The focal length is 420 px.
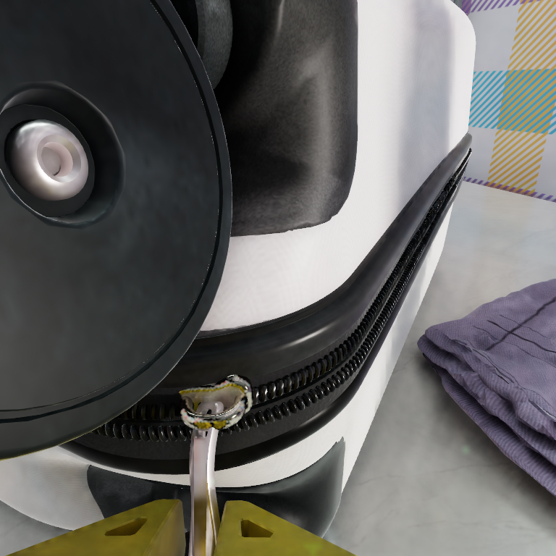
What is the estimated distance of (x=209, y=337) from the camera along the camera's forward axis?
0.281ft

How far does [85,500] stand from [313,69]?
0.507 ft

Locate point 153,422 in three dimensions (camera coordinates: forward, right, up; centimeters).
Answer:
(9.0, -2.6, -3.1)

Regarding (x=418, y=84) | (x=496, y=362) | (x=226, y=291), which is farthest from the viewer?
(x=496, y=362)

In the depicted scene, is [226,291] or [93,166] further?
[226,291]

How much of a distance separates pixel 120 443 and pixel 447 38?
20.8 centimetres

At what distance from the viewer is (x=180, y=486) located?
0.119 m

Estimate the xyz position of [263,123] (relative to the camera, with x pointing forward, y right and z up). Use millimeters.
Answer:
(85, -3, 31)

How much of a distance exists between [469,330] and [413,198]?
0.128 metres

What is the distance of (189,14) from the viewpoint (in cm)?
6.8

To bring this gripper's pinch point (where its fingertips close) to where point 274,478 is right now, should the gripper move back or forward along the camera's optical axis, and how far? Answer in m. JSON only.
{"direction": "forward", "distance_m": 0.033}

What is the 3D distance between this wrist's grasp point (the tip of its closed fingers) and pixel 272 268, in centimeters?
5.1

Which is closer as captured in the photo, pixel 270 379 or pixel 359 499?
pixel 270 379

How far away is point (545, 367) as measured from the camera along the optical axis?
0.219 meters

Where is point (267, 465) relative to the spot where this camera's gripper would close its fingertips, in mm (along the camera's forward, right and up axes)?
(27, 11, -1)

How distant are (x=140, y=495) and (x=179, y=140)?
0.141m

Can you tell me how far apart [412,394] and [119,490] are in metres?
0.161

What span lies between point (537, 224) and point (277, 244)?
50.3 centimetres

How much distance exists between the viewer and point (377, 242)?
0.409 feet

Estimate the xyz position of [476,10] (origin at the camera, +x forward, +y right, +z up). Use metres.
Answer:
(0.684, 0.322, 0.434)

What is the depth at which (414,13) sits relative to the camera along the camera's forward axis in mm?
134

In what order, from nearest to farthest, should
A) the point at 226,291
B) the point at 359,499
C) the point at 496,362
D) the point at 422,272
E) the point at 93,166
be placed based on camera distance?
the point at 93,166 → the point at 226,291 → the point at 359,499 → the point at 496,362 → the point at 422,272

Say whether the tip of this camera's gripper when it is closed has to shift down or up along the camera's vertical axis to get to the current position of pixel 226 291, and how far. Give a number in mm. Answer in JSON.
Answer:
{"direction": "up", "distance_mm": 45}

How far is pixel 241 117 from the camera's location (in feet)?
0.273

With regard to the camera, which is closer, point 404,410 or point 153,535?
point 153,535

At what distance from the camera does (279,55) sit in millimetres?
75

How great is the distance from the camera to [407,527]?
17.0 cm
